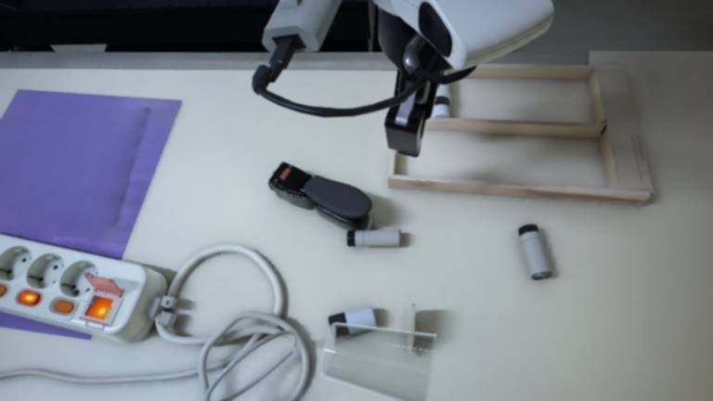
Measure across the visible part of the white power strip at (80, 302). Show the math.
True size ~ 8.0 cm
Opposite edges: (74, 330), (91, 254)
Apparent size = sqrt((91 - 74)**2 + (330 - 254)**2) = 78 px
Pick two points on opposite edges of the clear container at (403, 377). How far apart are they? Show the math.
True size ~ 9.8 cm
Opposite edges: (324, 340), (434, 356)
Apparent size = sqrt((434 - 324)**2 + (356 - 340)**2) = 111 px
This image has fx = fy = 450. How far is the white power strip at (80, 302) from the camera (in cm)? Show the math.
Depth = focal length * true size / apparent size = 450 * 8.0 / 78 = 46.2 cm
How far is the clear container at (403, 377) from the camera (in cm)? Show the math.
Depth = focal length * true size / apparent size = 450 * 9.8 / 111 = 39.7 cm
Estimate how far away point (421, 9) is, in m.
0.257
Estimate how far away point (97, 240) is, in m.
0.538
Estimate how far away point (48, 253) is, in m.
0.491
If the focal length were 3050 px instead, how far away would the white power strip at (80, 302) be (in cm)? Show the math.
Depth = focal length * true size / apparent size = 3050 * 8.0 / 78 = 312.8 cm
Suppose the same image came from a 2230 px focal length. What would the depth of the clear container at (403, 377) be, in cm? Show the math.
Depth = focal length * true size / apparent size = 2230 * 9.8 / 111 = 196.9 cm
